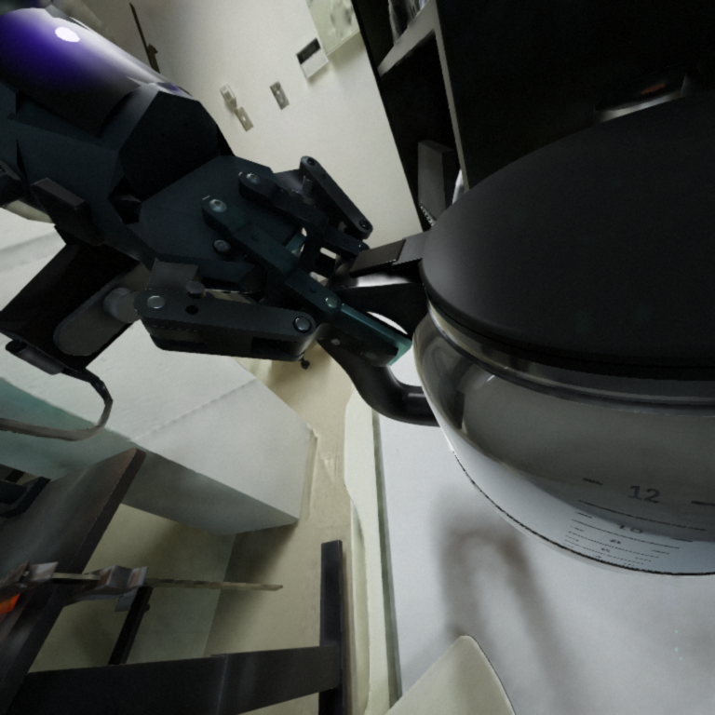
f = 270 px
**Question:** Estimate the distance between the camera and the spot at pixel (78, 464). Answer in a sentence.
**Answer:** The spot at pixel (78, 464) appears at a camera distance of 79.2 cm.

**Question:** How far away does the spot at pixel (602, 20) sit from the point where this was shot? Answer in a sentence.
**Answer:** The distance between the lens and the spot at pixel (602, 20) is 26.8 cm.

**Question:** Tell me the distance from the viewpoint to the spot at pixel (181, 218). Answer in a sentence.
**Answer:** From where the picture was taken, the spot at pixel (181, 218) is about 10.6 cm away.

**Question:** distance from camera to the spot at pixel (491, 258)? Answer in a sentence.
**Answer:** The estimated depth of the spot at pixel (491, 258) from the camera is 8.0 cm.

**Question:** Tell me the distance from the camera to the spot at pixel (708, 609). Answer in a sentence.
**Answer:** The camera is separated from the spot at pixel (708, 609) by 14.6 cm.

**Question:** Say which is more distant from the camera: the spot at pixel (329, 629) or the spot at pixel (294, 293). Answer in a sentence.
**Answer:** As for the spot at pixel (329, 629) and the spot at pixel (294, 293), the farther away is the spot at pixel (329, 629).

